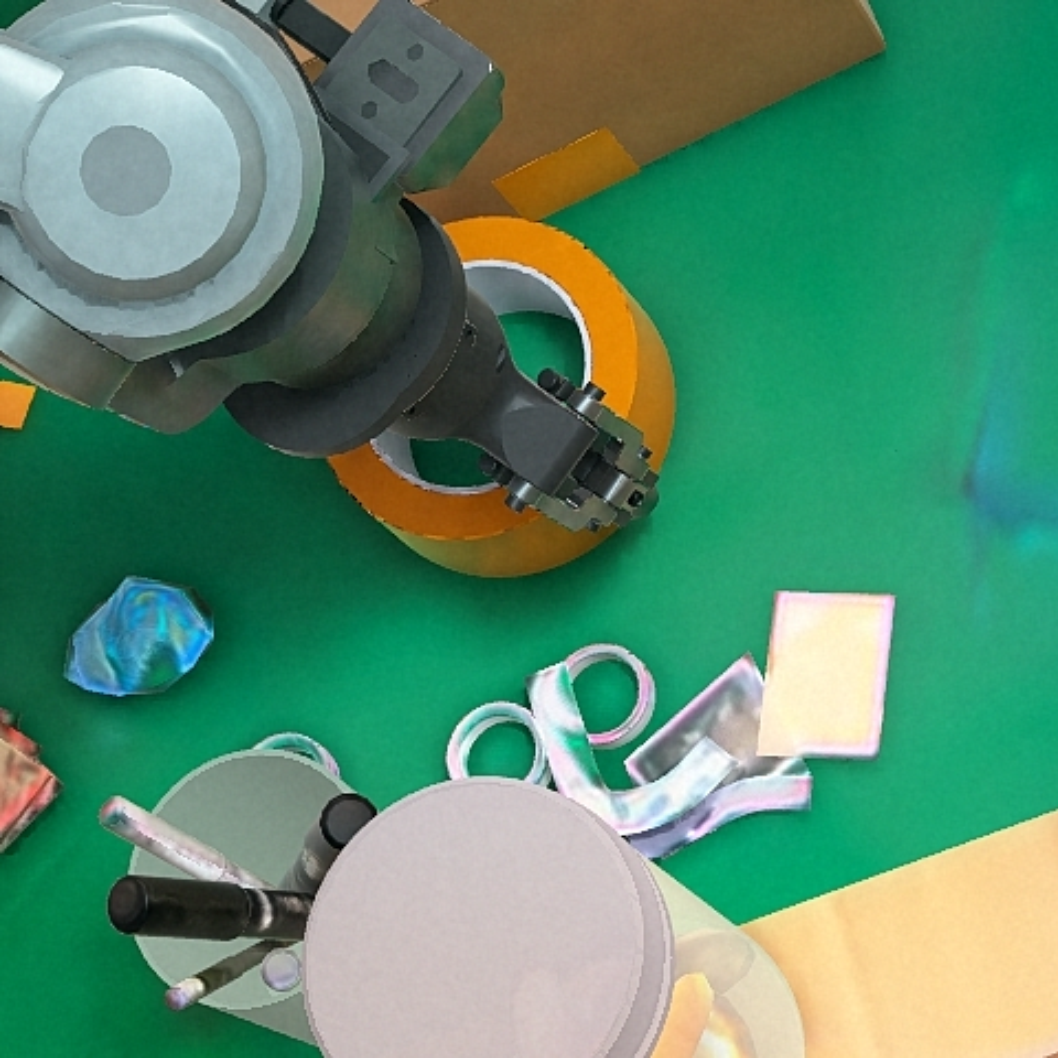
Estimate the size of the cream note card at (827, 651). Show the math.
Physical size: about 5.4 cm
Edges: (817, 757), (834, 592)
Size in pixels = sqrt((834 - 817)^2 + (757 - 592)^2) = 166 px
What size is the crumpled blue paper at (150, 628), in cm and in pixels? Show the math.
Physical size: about 4.8 cm
Edges: (90, 689), (191, 588)
Size in pixels = sqrt((191 - 90)^2 + (689 - 588)^2) = 143 px
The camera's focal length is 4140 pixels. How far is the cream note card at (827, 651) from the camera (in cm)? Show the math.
Depth = focal length * physical size / size in pixels = 4140 * 5.4 / 166 = 134.7 cm
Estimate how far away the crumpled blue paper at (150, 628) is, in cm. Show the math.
Depth = focal length * physical size / size in pixels = 4140 * 4.8 / 143 = 139.0 cm
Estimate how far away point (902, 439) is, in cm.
133.4
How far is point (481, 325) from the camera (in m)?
1.190
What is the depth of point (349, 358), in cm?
113.4
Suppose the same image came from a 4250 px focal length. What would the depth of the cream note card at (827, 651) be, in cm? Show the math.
Depth = focal length * physical size / size in pixels = 4250 * 5.4 / 166 = 138.3 cm
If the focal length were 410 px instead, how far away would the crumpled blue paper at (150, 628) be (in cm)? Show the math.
Depth = focal length * physical size / size in pixels = 410 * 4.8 / 143 = 13.8 cm
